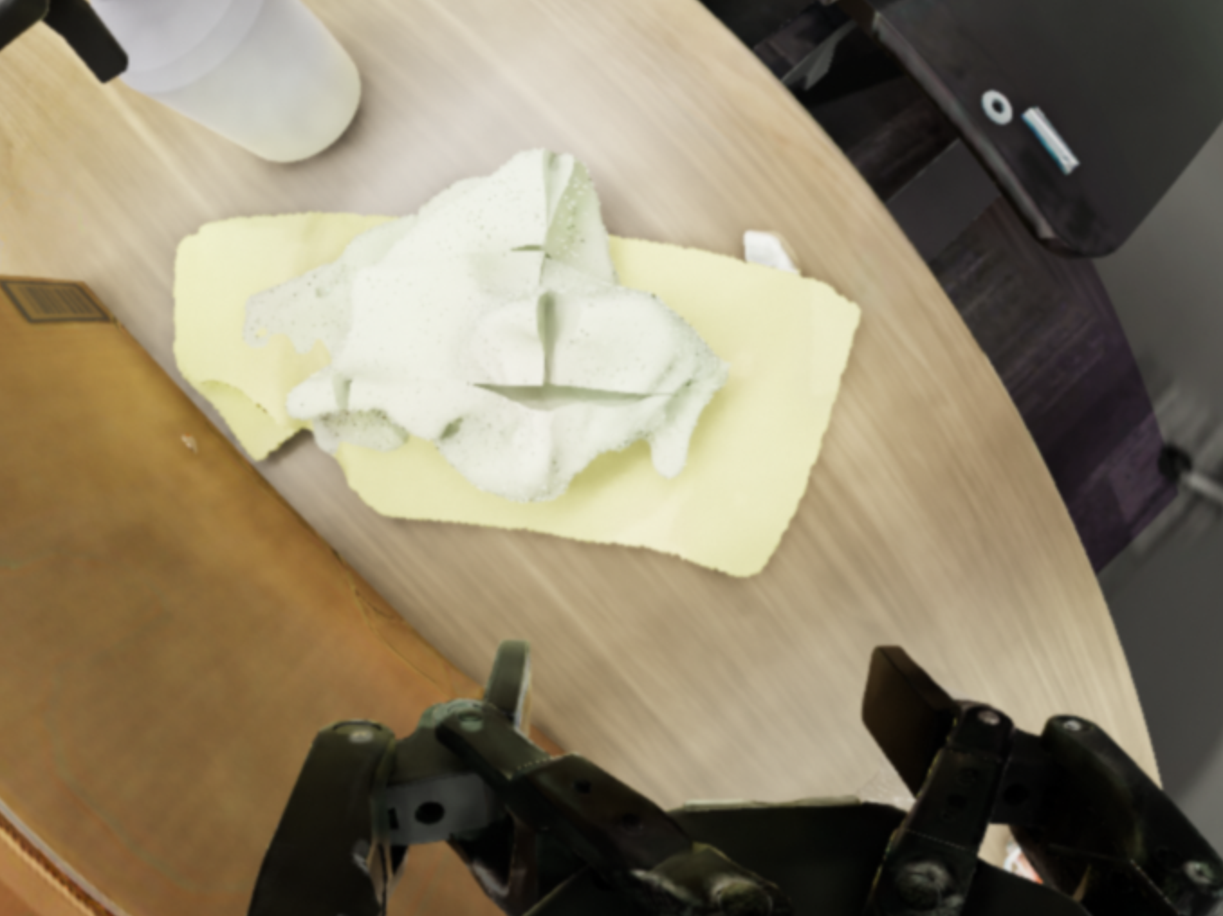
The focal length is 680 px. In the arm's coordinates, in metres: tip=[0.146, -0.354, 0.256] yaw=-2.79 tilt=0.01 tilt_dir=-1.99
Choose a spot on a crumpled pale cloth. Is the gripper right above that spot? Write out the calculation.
Crumpled pale cloth: pixel (522, 348)
Where the gripper would land: (641, 504)
Offset right in the picture ≈ -0.055 m
Offset up in the picture ≈ 0.078 m
Picture right, in the arm's axes = (cos(yaw), sin(yaw)) = (cos(-2.79), sin(-2.79)) = (-0.939, -0.344)
Picture up, in the arm's axes = (-sin(yaw), cos(yaw)) = (0.344, -0.939)
Move = offset right × picture right + offset up × picture up = -0.055 × (-0.939, -0.344) + 0.078 × (0.344, -0.939) = (0.078, -0.054) m
New position = tip + move = (0.146, -0.354) + (0.078, -0.054) = (0.224, -0.408) m
Distance to move = √(0.078² + (-0.054)²) = 0.095 m
Lined up (within 0.02 m)? 0.095 ≥ 0.02, so no
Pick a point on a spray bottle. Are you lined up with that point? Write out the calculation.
Spray bottle: pixel (260, 54)
Where the gripper would land: (641, 504)
Offset right in the picture ≈ -0.160 m
Offset up in the picture ≈ 0.205 m
Picture right, in the arm's axes = (cos(yaw), sin(yaw)) = (cos(-2.79), sin(-2.79)) = (-0.939, -0.344)
Picture up, in the arm's axes = (-sin(yaw), cos(yaw)) = (0.344, -0.939)
Move = offset right × picture right + offset up × picture up = -0.160 × (-0.939, -0.344) + 0.205 × (0.344, -0.939) = (0.221, -0.137) m
New position = tip + move = (0.146, -0.354) + (0.221, -0.137) = (0.367, -0.491) m
Distance to move = √(0.221² + (-0.137)²) = 0.260 m
Lined up (within 0.02 m)? 0.260 ≥ 0.02, so no
